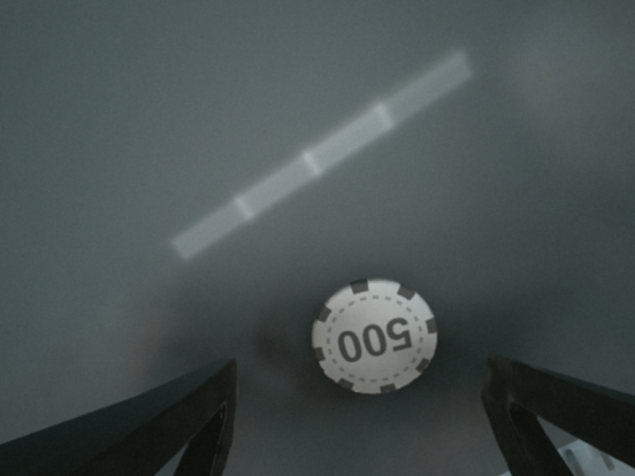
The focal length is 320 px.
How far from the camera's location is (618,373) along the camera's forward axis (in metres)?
0.103

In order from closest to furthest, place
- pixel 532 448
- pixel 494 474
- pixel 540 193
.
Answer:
pixel 532 448 < pixel 540 193 < pixel 494 474

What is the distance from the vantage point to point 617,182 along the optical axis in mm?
91

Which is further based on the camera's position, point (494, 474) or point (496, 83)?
point (494, 474)

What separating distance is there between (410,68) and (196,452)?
10.9 cm

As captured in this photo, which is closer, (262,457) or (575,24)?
(575,24)

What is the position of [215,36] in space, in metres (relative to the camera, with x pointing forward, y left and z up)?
(0.086, 0.027, 0.053)

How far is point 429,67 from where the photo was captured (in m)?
0.086

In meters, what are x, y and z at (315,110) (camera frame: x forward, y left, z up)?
(0.089, 0.000, 0.035)

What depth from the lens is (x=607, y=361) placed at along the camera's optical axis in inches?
4.03

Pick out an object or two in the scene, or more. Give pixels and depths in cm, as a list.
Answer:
- poker chip (390, 328): 9.7 cm

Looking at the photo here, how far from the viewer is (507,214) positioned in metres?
0.093

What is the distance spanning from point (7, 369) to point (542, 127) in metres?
0.185

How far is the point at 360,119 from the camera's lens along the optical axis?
0.292ft

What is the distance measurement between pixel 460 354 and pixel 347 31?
10.2 cm

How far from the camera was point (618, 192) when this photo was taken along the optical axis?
9.1cm

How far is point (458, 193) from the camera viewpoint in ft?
0.303

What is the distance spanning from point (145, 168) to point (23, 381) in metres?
0.088
